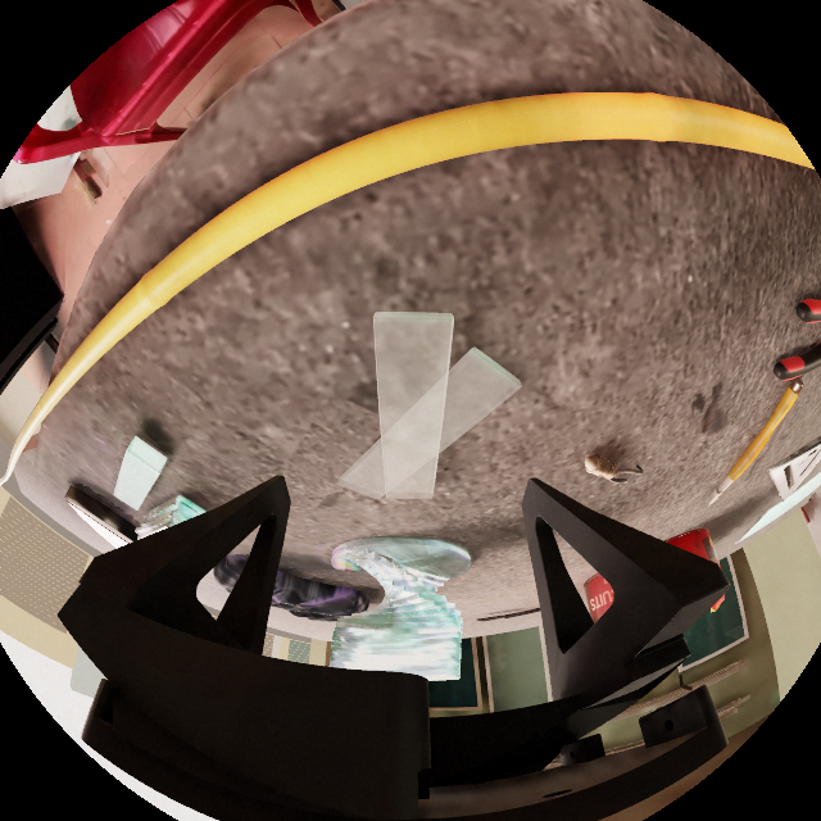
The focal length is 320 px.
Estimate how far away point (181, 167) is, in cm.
7.1
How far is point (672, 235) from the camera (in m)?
0.086
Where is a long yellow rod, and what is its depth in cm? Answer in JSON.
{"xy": [404, 141], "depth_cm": 6.4}
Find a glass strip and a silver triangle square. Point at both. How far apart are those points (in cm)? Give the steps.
Glass strip: at (406, 431), depth ≈ 14.8 cm
Silver triangle square: at (771, 471), depth ≈ 22.2 cm
Offset in the image plane ≈ 46.6 cm
Depth offset = 22.2 − 14.8 = 7.4 cm
Distance = √(offset in the image plane² + depth offset²) = √(46.6² + 7.4²) = 47.2 cm
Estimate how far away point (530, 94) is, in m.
0.060
